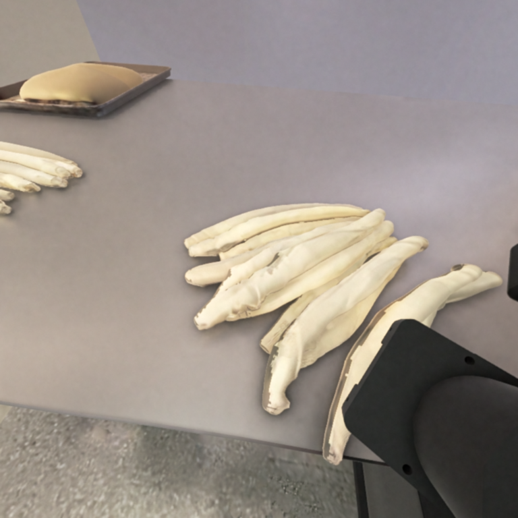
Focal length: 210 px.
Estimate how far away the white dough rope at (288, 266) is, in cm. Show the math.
Physical span ≈ 4.4 cm
Endpoints: (278, 251), (296, 277)
Span in the image = √((296 - 278)² + (277 - 251)²) = 32 px
Distance = focal length · physical span / span in the image = 210 · 4.4 / 32 = 28.9 cm
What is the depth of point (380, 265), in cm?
29.7
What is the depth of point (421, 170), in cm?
57.4
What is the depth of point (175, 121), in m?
0.735
